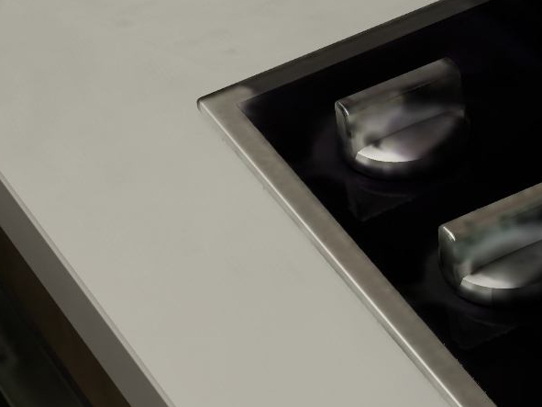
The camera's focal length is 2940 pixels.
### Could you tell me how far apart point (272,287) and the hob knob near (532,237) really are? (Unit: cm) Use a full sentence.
The real-world distance between point (272,287) and the hob knob near (532,237) is approximately 8.3 centimetres.

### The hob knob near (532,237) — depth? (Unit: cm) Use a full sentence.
From the lens, the hob knob near (532,237) is about 88.0 centimetres away.

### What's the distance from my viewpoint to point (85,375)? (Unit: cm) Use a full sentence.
Point (85,375) appears at a camera distance of 106.0 centimetres.

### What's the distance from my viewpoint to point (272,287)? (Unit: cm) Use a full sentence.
The range from the camera to point (272,287) is 90.3 centimetres.

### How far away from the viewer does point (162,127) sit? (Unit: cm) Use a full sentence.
Point (162,127) sits 97.4 centimetres from the camera.

